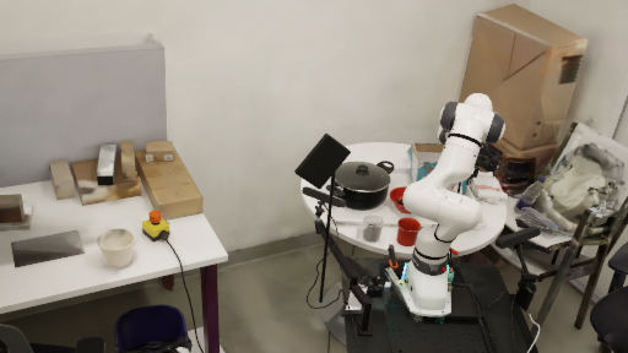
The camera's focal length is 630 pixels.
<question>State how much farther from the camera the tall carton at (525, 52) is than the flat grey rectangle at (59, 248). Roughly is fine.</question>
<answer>Approximately 3ft</answer>
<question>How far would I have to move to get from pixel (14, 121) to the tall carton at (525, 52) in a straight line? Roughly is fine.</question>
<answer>Approximately 8ft</answer>
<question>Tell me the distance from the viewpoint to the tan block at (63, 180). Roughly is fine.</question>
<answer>Approximately 8ft</answer>
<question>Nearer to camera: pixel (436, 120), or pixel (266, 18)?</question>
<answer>Pixel (266, 18)</answer>
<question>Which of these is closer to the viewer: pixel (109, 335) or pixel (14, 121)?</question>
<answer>Pixel (14, 121)</answer>
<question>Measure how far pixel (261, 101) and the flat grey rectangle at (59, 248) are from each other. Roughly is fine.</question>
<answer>Approximately 4ft</answer>
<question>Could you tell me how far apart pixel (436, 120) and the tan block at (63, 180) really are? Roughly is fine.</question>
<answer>Approximately 7ft</answer>
